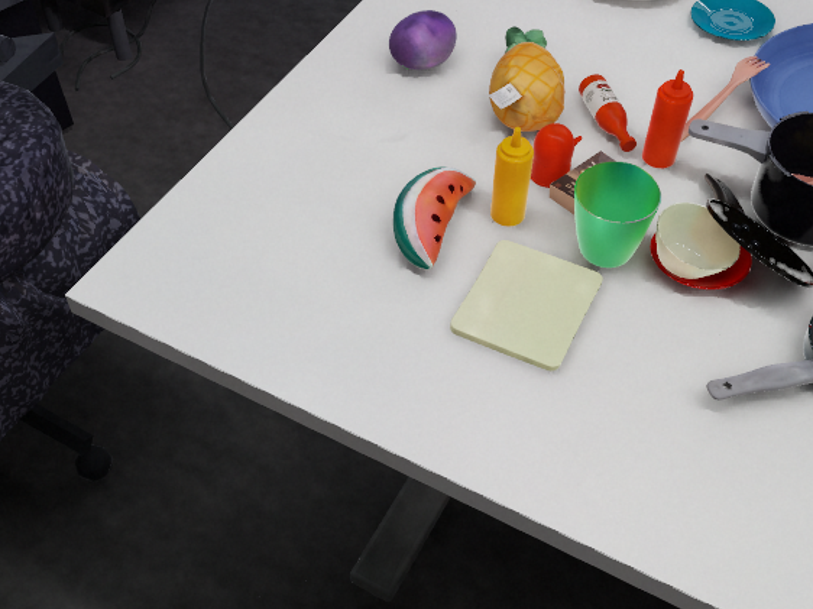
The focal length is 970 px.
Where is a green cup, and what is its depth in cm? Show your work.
Pixel: (605, 224)
Edges: (617, 162), (617, 265)
Size in the image = 265 - 162 = 103 px
Actual size ≈ 9.8 cm
Depth = focal length × actual size / size in the image = 970 × 9.8 / 103 = 92.3 cm
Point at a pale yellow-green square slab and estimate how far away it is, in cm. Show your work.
Pixel: (546, 300)
Edges: (474, 283), (579, 324)
Size in the image = √((579 - 474)² + (324 - 283)²) = 113 px
Actual size ≈ 10.4 cm
Depth = focal length × actual size / size in the image = 970 × 10.4 / 113 = 89.3 cm
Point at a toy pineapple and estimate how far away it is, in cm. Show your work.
Pixel: (521, 99)
Edges: (492, 76), (564, 82)
Size in the image = √((564 - 492)² + (82 - 76)²) = 72 px
Actual size ≈ 7.6 cm
Depth = focal length × actual size / size in the image = 970 × 7.6 / 72 = 102.4 cm
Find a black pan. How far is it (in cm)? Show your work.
Pixel: (741, 230)
Edges: (714, 197), (807, 287)
Size in the image = √((807 - 714)² + (287 - 197)²) = 129 px
Actual size ≈ 12.3 cm
Depth = focal length × actual size / size in the image = 970 × 12.3 / 129 = 92.5 cm
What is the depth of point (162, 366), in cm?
182.8
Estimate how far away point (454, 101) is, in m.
1.11
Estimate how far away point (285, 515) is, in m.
1.61
